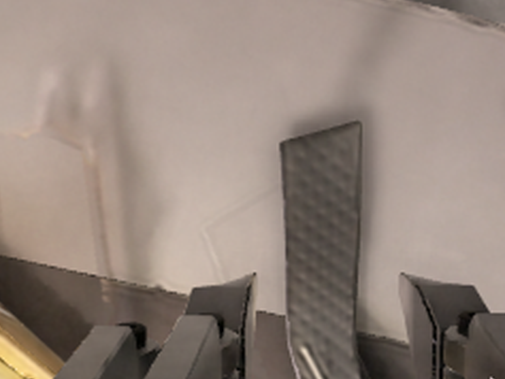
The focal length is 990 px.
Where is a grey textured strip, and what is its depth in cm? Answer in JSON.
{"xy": [314, 158], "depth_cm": 24.7}
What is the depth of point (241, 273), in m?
0.257
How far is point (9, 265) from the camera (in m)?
0.253
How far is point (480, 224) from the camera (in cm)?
25.8
